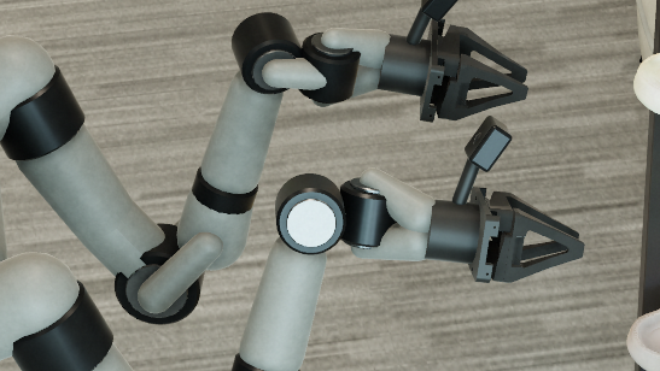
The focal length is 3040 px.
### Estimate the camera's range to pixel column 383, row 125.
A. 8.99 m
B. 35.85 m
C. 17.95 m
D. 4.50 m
D.

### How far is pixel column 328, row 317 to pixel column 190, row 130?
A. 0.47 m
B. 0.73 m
A.

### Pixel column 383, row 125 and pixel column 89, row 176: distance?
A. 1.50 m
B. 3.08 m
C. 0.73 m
A.

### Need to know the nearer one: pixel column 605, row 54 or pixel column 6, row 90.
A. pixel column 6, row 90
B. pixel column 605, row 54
A.

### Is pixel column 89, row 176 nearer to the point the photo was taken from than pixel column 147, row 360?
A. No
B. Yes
B.

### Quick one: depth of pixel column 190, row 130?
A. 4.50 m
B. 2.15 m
A.

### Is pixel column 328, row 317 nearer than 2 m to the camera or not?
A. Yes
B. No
B.

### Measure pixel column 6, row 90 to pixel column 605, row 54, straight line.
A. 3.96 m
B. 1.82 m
B.

